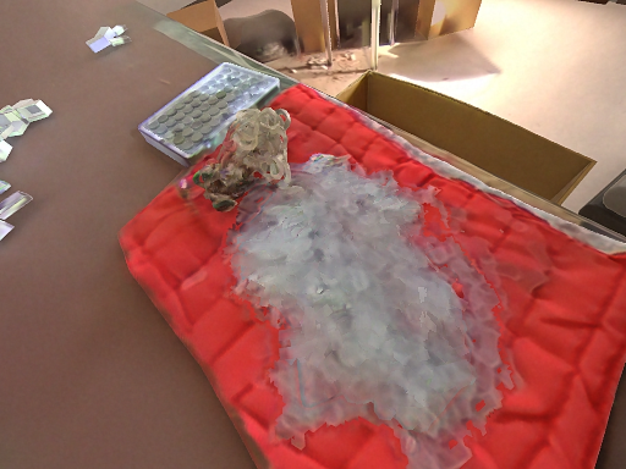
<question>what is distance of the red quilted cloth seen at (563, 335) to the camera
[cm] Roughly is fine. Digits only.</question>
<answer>13</answer>
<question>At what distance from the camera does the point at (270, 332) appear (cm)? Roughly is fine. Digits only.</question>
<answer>15</answer>
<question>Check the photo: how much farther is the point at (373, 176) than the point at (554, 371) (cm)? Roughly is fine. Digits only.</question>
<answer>7</answer>
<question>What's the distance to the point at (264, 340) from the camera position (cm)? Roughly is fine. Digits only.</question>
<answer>15</answer>
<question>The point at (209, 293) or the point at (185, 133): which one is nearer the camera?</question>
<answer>point at (209, 293)</answer>
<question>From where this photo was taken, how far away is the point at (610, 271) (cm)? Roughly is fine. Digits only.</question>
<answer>14</answer>
